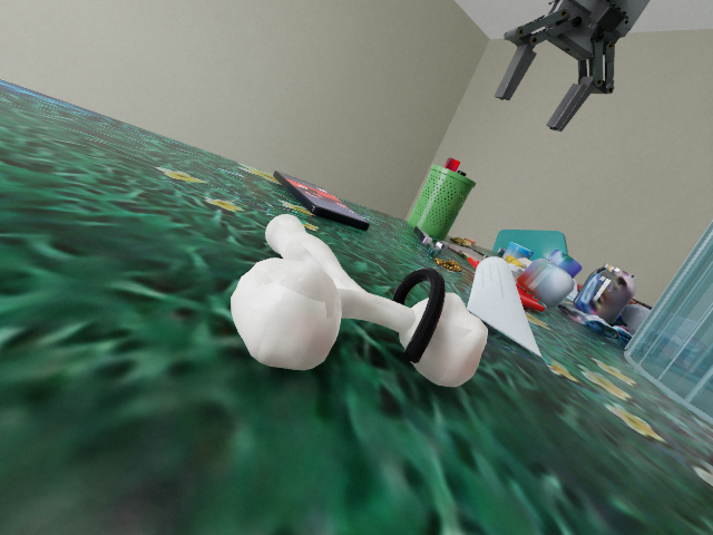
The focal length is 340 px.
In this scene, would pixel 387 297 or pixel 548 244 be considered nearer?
pixel 387 297

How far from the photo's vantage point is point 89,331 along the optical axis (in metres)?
0.084

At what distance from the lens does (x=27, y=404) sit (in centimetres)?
6.2

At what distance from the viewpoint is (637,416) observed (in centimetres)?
19.0

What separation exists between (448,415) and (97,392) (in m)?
0.098

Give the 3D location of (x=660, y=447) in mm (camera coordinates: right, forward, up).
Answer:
(145, 163, -86)

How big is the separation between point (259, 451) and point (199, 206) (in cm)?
17.5

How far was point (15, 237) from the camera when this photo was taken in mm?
106

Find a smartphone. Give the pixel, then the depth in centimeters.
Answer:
[350, 217], 35.0 centimeters

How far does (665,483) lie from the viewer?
0.133 metres

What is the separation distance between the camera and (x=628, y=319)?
519mm

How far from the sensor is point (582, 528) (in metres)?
0.091

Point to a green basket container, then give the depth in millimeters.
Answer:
[423, 217], 577 millimeters

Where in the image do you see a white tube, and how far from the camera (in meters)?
(497, 312), 0.230 meters

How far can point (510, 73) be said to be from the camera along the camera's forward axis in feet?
1.375

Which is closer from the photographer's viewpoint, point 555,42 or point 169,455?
point 169,455

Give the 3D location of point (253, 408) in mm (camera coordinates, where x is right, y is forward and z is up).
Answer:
(-25, 83, -34)

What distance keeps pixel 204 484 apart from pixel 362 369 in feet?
0.210

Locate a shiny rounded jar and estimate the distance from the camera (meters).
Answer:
(603, 302), 0.481 meters

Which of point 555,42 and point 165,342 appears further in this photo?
point 555,42

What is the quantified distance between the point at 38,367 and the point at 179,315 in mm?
36
